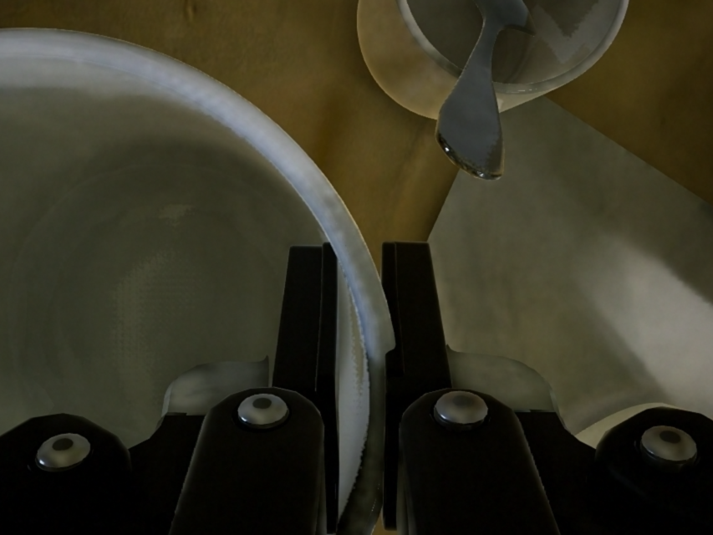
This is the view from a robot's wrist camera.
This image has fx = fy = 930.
Comparing the silver utensil at (461,121) with the point at (600,465), the nearer to the camera is the point at (600,465).
Comparing the point at (198,137) with the point at (367,390), the nearer to the camera is the point at (367,390).
Comparing the point at (460,136) with the point at (104,420), the nearer to the camera is the point at (104,420).
